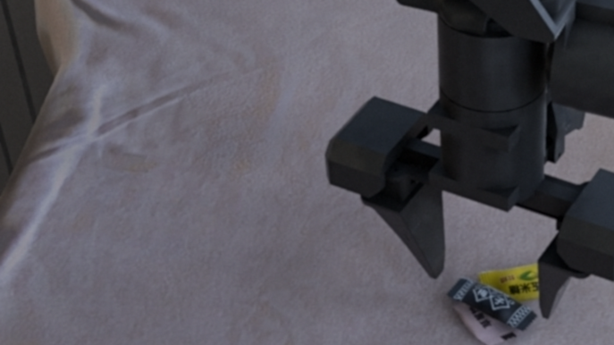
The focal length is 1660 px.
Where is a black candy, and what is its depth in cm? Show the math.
Location: (467, 295)
Edges: (454, 284), (532, 322)
Span in the image = √((532 − 454)² + (322 − 284)²) = 87 px
True span ≈ 5.3 cm
Distance = focal length × true span / span in the image = 1660 × 5.3 / 87 = 101.1 cm
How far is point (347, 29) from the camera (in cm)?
121.5
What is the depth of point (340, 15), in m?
1.23
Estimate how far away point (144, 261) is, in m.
1.04
